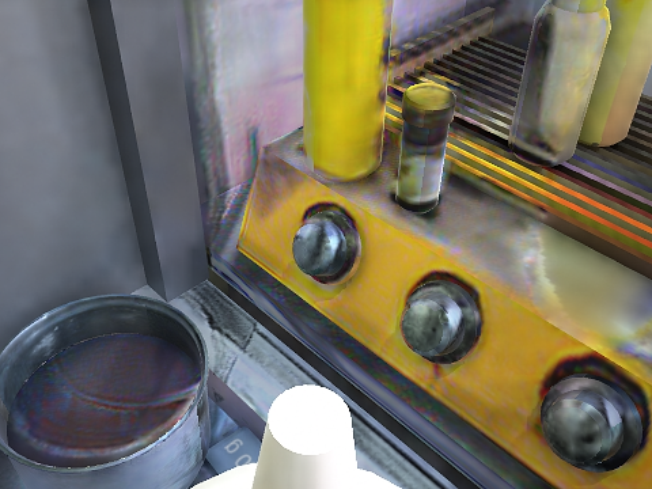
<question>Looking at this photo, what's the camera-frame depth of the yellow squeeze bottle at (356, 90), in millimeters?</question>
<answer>498</answer>
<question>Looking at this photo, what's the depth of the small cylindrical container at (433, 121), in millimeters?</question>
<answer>467</answer>
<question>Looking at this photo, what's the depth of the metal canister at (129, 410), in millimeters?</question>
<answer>553</answer>
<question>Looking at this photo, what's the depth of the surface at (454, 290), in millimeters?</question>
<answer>478</answer>
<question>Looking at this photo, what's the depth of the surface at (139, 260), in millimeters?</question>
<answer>655</answer>
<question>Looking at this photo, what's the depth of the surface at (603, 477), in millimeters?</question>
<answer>435</answer>
